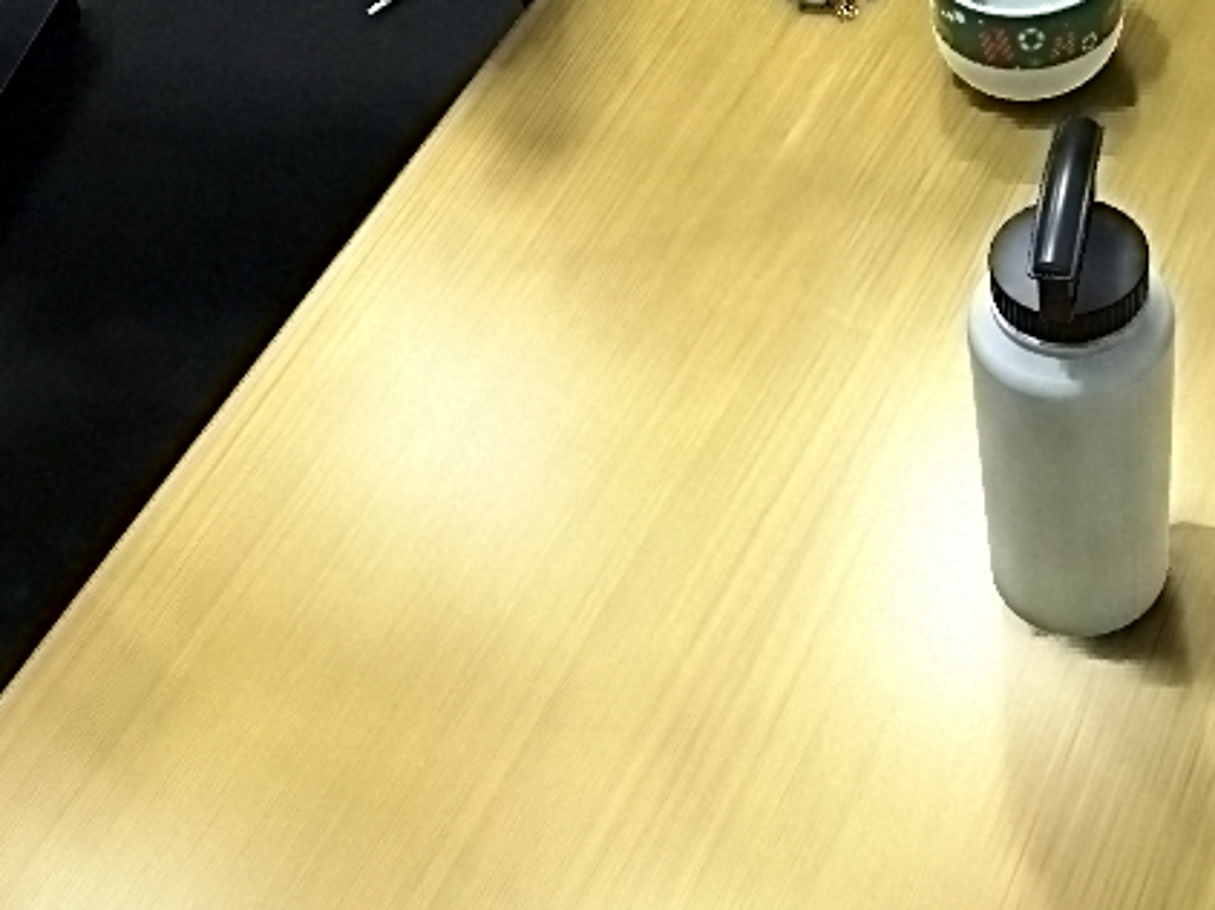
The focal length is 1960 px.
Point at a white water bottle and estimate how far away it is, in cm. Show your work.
Location: (1066, 496)
Endpoints: (979, 455), (1171, 448)
Span in the image = √((1171 − 979)² + (455 − 448)²) = 192 px
Physical span ≈ 8.8 cm
Distance = focal length × physical span ÷ span in the image = 1960 × 8.8 ÷ 192 = 89.8 cm
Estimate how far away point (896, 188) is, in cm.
118.1
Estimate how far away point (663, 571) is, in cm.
103.0
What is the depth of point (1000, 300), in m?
0.819
